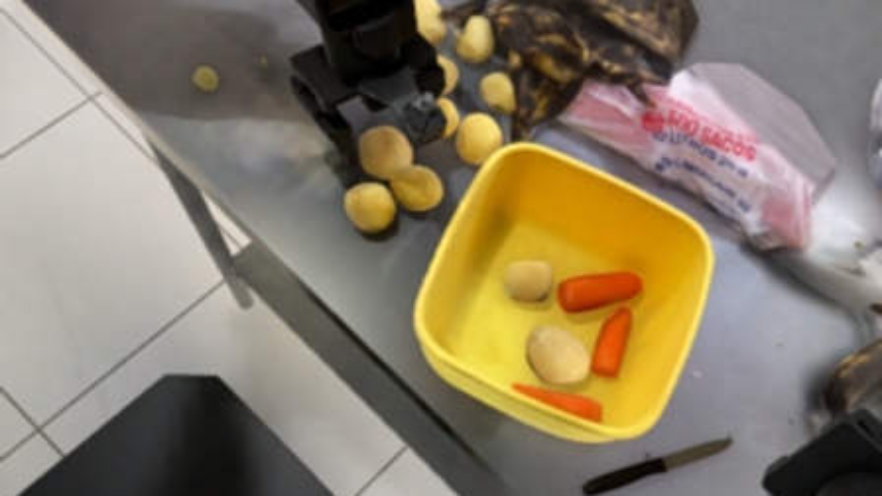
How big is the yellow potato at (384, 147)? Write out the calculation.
Physical size ≈ 4.7 cm
Edge pixels: (384, 125), (384, 179)
Size in pixels = 179 - 125 = 54 px
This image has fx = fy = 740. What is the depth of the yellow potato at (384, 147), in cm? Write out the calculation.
Depth = focal length * physical size / size in pixels = 740 * 4.7 / 54 = 64.4 cm
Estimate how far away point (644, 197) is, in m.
0.609
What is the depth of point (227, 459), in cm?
125.4
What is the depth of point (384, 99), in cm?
55.4
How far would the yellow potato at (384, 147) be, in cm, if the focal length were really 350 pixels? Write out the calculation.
Depth = focal length * physical size / size in pixels = 350 * 4.7 / 54 = 30.5 cm
